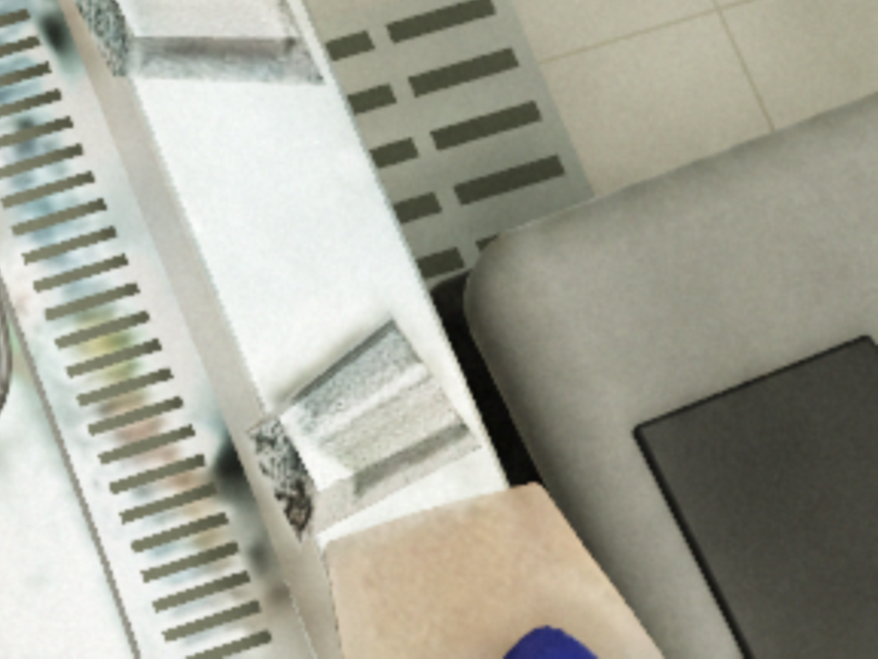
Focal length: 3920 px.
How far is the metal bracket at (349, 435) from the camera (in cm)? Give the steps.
Real span ~ 7.4 cm
Opposite edges: (271, 488), (435, 379)
Apparent span = sqrt((435 - 271)**2 + (488 - 379)**2) = 197 px
Distance = focal length * real span / apparent span = 3920 * 7.4 / 197 = 147.2 cm
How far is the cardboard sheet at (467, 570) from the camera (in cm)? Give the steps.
Real span ~ 10.3 cm
Opposite edges: (326, 570), (600, 570)
Apparent span = 600 - 326 = 274 px
Distance = focal length * real span / apparent span = 3920 * 10.3 / 274 = 147.4 cm
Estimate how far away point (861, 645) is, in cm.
207.9
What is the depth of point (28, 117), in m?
1.578
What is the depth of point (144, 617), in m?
1.499
